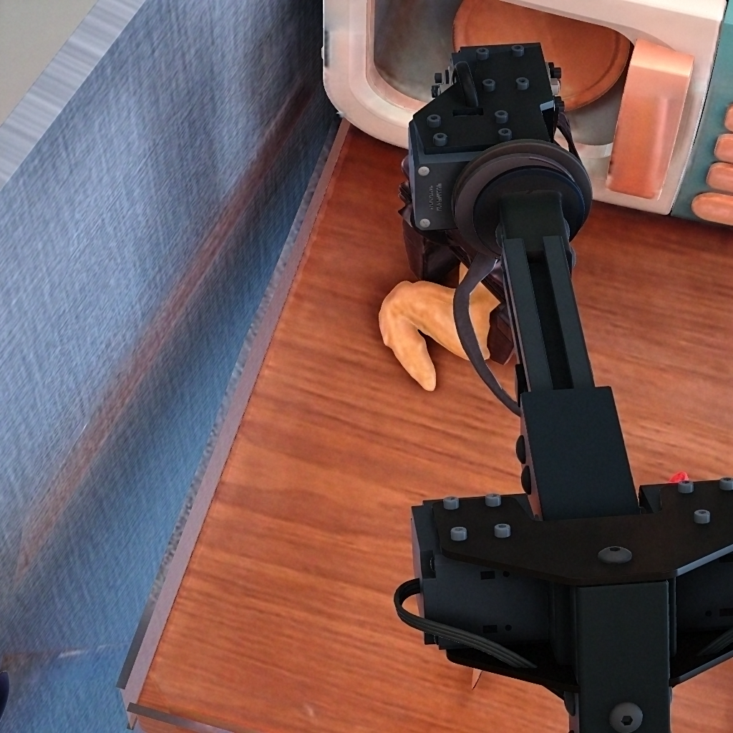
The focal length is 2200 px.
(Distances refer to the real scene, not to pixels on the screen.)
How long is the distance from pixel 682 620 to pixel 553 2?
36.8 centimetres

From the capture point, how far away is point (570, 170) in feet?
2.51

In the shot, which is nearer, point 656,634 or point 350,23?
point 656,634

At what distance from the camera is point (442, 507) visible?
627 millimetres

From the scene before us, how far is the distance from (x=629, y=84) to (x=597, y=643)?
387 mm

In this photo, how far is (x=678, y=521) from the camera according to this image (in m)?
0.61

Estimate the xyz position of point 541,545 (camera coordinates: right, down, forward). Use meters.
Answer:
(0.047, 0.048, 0.595)

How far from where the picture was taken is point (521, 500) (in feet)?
2.08

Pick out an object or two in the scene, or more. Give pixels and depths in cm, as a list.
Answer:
- chicken wing [401, 335]: 97.2 cm

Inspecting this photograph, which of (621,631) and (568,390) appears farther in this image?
(568,390)

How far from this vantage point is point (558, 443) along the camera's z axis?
651 mm

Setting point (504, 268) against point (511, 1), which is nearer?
point (504, 268)

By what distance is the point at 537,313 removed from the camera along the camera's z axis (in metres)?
0.71

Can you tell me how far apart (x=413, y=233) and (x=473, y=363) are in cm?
19.5

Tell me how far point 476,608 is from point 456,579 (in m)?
0.01

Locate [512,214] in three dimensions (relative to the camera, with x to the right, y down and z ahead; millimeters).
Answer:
(50, -52, 753)

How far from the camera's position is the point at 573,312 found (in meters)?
0.71

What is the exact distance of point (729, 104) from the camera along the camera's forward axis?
929 mm
